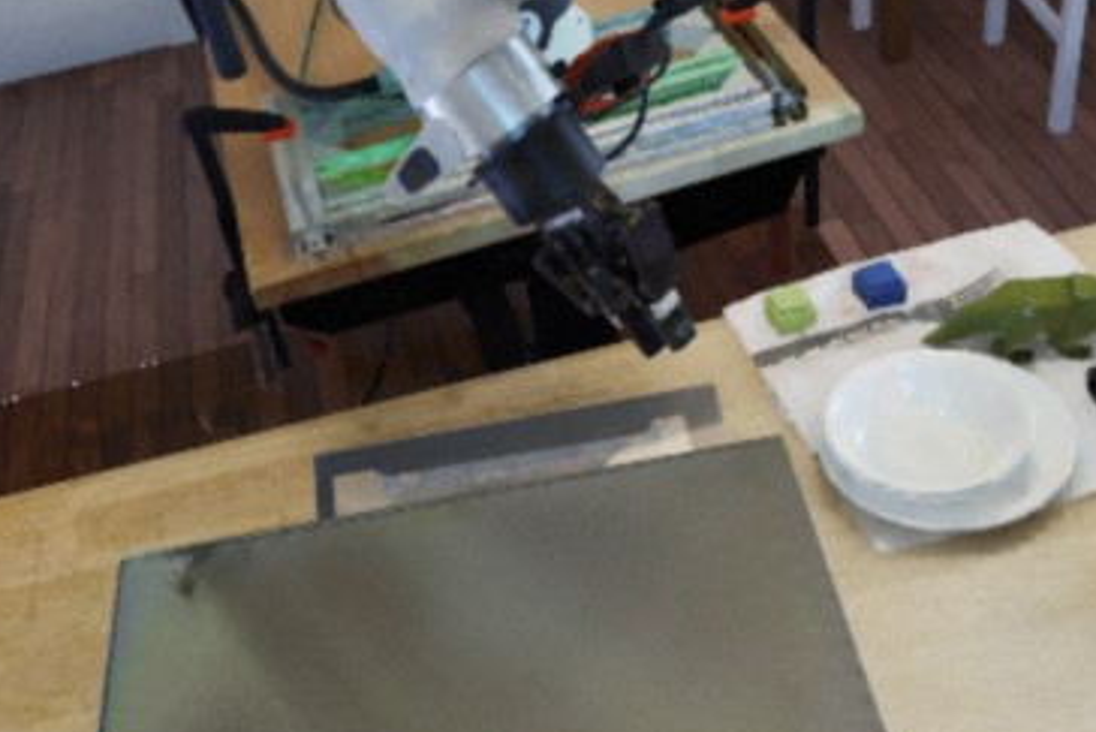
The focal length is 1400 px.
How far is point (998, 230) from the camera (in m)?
1.15
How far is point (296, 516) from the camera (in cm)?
102.8
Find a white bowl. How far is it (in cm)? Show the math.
Position in the image: (931, 417)
Edges: (825, 421), (1035, 421)
Apparent size = 1035 - 825 = 210 px
Actual size ≈ 13.5 cm
Distance = focal length · actual size / apparent size = 1400 · 13.5 / 210 = 90.0 cm
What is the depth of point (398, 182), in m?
0.91
